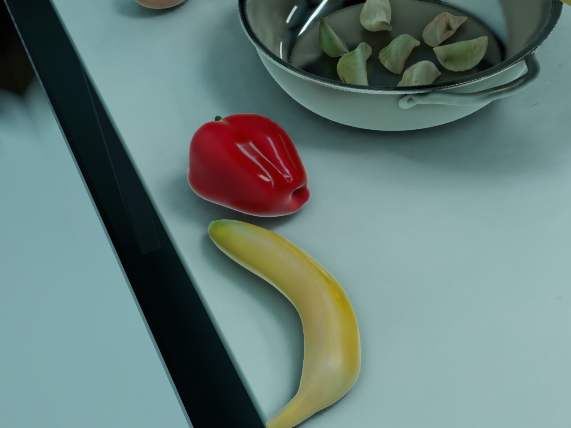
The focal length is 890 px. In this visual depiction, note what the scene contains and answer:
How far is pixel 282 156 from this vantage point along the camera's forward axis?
67.0 cm

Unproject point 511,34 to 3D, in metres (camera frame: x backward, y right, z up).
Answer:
(-0.821, 0.207, 0.165)

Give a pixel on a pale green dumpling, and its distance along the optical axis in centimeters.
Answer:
(470, 49), 79.6 centimeters

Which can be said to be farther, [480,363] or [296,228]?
[296,228]

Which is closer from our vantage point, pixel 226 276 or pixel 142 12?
pixel 226 276

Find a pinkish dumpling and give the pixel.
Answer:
(444,24)

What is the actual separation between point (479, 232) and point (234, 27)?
350 mm

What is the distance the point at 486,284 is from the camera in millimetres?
637

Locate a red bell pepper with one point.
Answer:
(247,161)

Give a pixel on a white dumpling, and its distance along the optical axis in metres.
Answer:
(381, 13), 0.840 metres

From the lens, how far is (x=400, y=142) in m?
0.747

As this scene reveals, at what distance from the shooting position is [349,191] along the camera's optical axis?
0.713 m

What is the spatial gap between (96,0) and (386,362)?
1.770ft

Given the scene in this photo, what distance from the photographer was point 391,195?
2.315 ft

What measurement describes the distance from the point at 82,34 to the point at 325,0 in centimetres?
24.6

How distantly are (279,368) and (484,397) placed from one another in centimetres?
13.6

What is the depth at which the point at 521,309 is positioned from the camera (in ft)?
2.033

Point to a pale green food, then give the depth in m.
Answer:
(351, 73), 0.786 m

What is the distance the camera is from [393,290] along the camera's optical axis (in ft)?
2.103

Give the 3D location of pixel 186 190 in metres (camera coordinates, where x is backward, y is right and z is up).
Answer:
(-0.729, -0.081, 0.019)

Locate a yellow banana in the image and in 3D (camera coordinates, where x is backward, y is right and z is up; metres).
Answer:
(264, 253), at (-0.632, -0.015, -0.028)

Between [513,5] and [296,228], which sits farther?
[513,5]

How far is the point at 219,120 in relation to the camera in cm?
69.4
